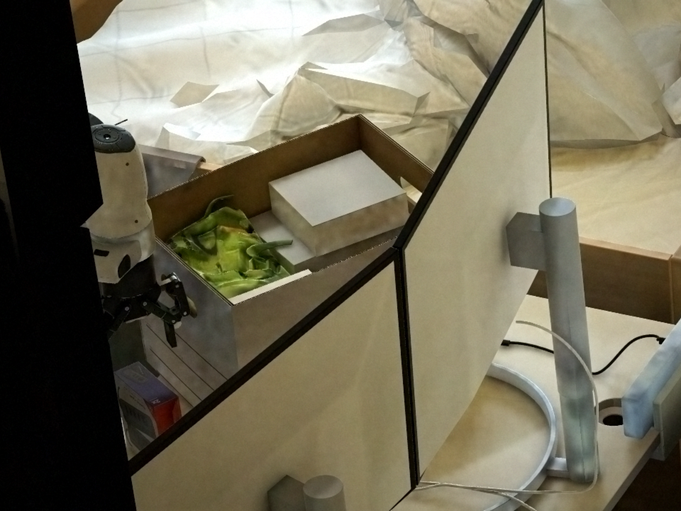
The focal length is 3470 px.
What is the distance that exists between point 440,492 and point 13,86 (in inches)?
68.88

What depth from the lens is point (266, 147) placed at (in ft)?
19.164

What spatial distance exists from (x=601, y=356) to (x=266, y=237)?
507mm

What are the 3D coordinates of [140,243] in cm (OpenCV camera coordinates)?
(-26.5, -1.5, 458.4)

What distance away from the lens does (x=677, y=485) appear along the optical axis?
5226 mm

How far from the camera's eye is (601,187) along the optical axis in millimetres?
5800

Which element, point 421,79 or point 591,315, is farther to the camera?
point 421,79

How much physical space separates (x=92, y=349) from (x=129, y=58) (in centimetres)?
300.3

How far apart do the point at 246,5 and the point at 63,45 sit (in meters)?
3.240

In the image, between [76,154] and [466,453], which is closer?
[76,154]

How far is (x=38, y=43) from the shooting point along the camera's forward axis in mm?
3077

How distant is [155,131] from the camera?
604.0 centimetres

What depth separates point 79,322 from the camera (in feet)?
10.535

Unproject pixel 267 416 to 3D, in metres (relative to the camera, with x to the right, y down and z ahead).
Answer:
(-0.085, 0.187, 4.024)

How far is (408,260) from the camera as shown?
4.213 meters

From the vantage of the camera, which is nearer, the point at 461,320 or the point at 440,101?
the point at 461,320

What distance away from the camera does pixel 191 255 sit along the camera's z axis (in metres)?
4.901
